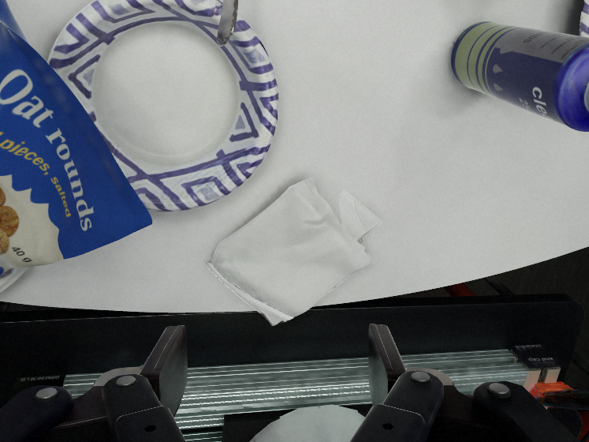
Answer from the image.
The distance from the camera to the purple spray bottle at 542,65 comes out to 0.326 meters.
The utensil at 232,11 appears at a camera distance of 0.285 meters.
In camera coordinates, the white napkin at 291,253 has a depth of 0.461 meters.
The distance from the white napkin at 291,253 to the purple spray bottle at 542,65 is 0.234 meters.
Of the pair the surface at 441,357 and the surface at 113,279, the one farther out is the surface at 441,357.
